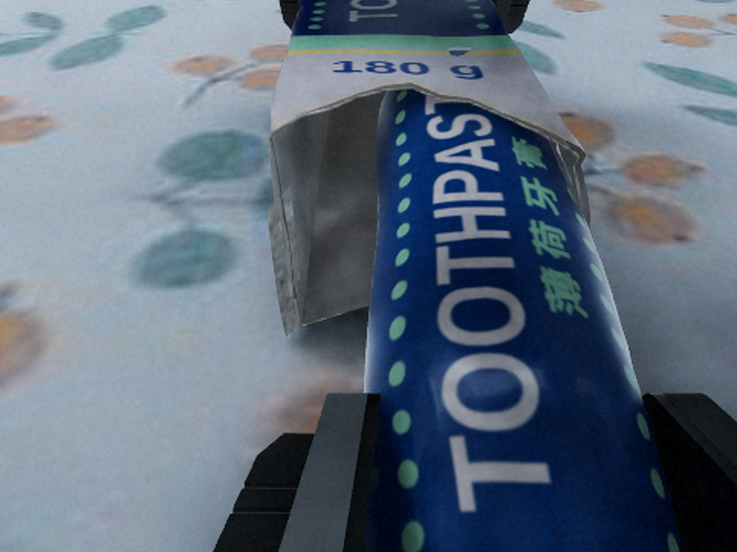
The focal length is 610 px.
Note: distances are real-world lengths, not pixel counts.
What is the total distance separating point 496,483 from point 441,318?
21 millimetres

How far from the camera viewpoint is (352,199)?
15.2 centimetres

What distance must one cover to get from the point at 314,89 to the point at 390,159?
0.062ft

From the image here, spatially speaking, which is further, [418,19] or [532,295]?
[418,19]

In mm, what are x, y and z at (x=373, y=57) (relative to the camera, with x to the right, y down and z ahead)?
(1, -46, 125)

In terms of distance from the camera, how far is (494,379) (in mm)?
71

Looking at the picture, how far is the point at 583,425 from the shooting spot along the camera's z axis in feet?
0.22

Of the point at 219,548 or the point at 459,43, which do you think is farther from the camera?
the point at 459,43

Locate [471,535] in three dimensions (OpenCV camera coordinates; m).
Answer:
(0.011, 0.026, 0.063)

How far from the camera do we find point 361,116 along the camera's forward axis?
0.19 metres

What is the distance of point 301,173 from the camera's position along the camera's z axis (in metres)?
0.13

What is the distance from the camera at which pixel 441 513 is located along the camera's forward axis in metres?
0.07

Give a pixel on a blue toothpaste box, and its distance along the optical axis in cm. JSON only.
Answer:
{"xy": [421, 5], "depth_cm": 15.4}

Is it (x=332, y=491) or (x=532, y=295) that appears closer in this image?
(x=332, y=491)

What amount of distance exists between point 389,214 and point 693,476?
58mm

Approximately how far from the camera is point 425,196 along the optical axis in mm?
98

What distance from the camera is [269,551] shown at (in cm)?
5.6
